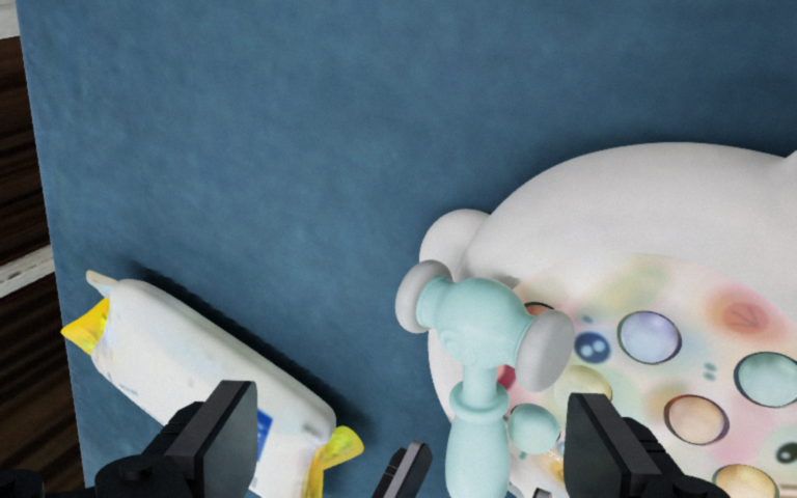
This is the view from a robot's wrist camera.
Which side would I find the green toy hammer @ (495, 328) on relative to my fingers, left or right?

Right

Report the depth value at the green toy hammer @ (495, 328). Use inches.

10.5 inches

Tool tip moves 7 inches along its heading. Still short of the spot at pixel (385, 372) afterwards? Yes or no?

Yes

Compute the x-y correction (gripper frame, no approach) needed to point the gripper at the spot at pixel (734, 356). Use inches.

4.8 inches right and 0.8 inches down

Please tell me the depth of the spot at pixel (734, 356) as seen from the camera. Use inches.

10.2 inches

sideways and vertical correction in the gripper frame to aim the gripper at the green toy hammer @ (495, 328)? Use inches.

1.3 inches right and 0.5 inches down

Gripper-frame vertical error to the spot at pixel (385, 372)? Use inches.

3.5 inches down

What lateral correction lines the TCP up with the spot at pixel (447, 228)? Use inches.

0.7 inches right

